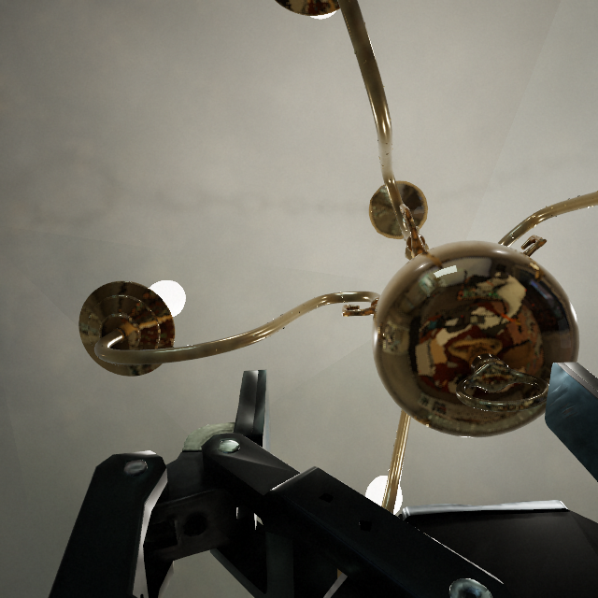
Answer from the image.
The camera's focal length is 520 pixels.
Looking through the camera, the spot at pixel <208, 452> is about 11 centimeters away.
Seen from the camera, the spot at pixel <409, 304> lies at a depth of 28 centimeters.
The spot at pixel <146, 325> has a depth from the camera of 43 centimeters.
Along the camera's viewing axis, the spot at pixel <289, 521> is 9 centimeters out.
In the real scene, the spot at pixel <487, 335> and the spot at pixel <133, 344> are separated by 28 centimeters, point to point.
